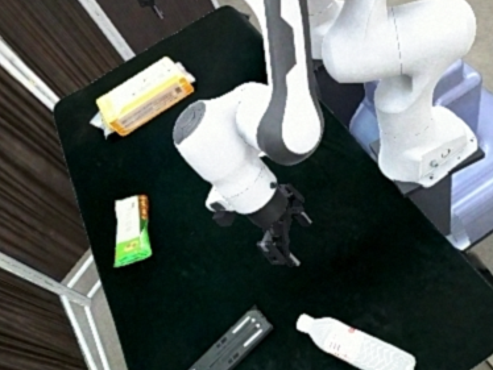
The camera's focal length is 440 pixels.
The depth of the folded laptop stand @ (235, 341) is 902 mm.
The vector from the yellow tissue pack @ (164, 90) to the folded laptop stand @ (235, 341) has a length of 798 mm.
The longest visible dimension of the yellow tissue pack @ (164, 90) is 318 mm.
